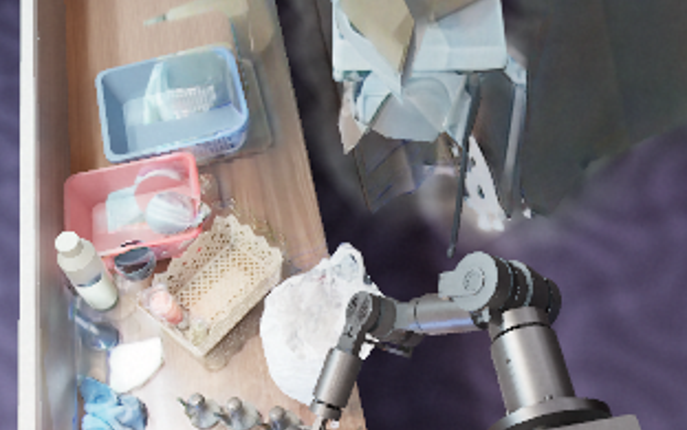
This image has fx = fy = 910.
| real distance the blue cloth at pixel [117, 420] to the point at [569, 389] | 3 ft. |
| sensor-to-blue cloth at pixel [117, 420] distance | 6 ft. |
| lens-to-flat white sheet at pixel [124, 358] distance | 7 ft. |
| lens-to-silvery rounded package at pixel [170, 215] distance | 7 ft. |
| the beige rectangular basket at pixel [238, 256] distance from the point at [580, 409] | 4 ft. |
